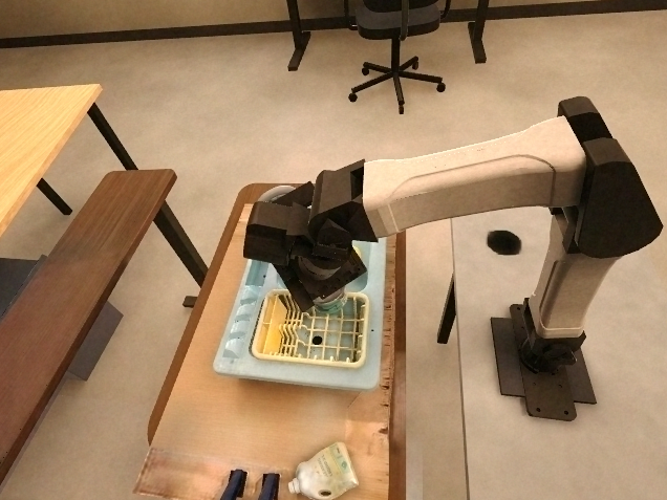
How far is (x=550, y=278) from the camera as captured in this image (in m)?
0.437

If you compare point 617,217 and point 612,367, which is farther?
point 612,367

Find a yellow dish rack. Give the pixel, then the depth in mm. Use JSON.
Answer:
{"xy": [273, 335], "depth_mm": 619}

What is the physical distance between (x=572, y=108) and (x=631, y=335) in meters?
0.535

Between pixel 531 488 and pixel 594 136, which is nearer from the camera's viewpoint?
pixel 594 136

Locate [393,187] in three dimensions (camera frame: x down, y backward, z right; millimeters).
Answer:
(-57, -335, 55)

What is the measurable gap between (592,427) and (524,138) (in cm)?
50.1

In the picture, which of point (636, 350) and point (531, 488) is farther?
point (636, 350)

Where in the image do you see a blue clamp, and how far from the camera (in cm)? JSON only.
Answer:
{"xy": [240, 479], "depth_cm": 54.0}

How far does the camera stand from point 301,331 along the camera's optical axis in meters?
0.668

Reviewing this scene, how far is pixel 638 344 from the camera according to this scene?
63.5cm

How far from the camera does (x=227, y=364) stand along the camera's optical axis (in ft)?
1.927

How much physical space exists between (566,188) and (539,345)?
12.16 inches

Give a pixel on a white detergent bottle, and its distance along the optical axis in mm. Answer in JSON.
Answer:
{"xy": [320, 477], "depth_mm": 524}

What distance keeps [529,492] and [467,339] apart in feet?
0.780

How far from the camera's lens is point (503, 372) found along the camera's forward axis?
619 mm

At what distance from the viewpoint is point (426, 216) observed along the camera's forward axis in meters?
0.353

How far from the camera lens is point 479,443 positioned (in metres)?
0.567

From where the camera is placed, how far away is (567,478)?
528 millimetres

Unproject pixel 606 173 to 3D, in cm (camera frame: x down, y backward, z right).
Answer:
(-5.7, -27.3, 20.3)
